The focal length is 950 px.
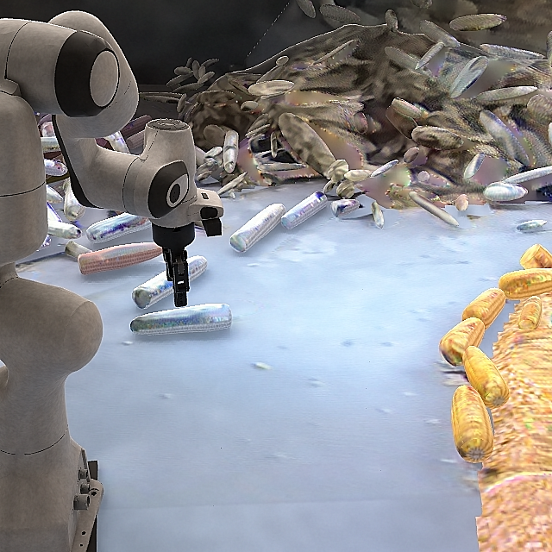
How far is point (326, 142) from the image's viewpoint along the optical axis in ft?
7.667

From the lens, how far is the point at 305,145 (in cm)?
228.8

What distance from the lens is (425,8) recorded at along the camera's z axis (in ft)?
8.089

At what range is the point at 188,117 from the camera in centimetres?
251.1

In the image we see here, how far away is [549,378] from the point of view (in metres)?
1.663

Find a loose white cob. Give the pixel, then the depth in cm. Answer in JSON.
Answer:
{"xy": [219, 320], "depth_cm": 177.3}

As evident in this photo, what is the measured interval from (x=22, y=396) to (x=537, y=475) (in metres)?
0.783

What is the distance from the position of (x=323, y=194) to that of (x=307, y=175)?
15.1 cm

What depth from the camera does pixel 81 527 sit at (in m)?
1.372

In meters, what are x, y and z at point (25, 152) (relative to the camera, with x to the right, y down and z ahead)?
(-0.294, -0.145, 1.114)

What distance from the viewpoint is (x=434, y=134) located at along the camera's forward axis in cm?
228.7

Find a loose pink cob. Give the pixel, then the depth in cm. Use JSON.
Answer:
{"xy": [103, 264], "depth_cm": 192.9}

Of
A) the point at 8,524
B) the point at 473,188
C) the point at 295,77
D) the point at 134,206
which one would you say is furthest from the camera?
the point at 295,77

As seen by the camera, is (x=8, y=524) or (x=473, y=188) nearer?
(x=8, y=524)

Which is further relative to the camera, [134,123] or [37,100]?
[134,123]

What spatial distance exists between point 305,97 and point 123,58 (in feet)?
3.661

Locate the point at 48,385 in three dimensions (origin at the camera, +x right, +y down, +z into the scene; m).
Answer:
(-0.298, 0.144, 1.243)

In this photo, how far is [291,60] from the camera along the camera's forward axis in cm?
242.8

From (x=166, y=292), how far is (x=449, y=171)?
798 mm
